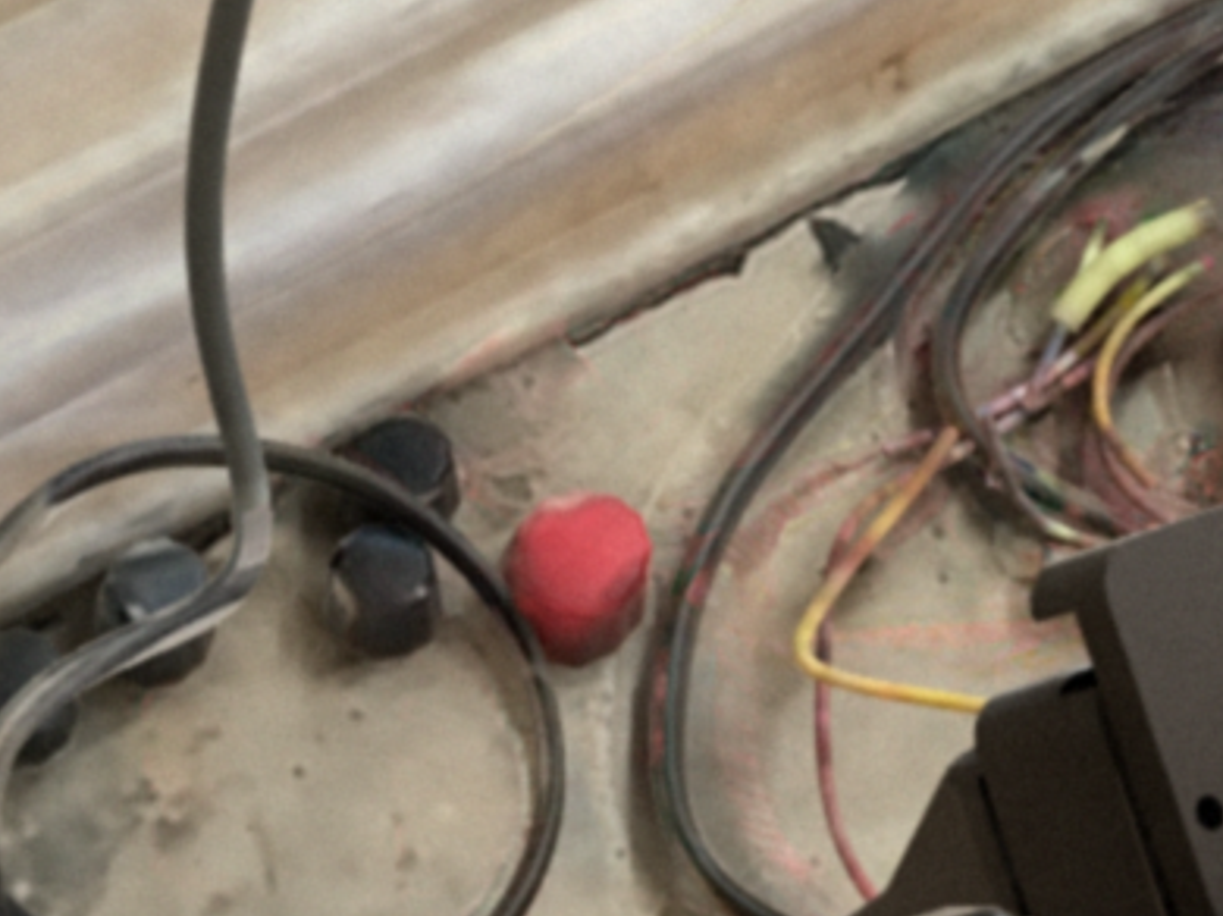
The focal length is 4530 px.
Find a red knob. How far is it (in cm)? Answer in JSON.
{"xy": [597, 553], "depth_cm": 81.0}
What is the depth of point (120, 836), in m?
0.811
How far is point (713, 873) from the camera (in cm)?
79.4
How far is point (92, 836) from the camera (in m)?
0.811
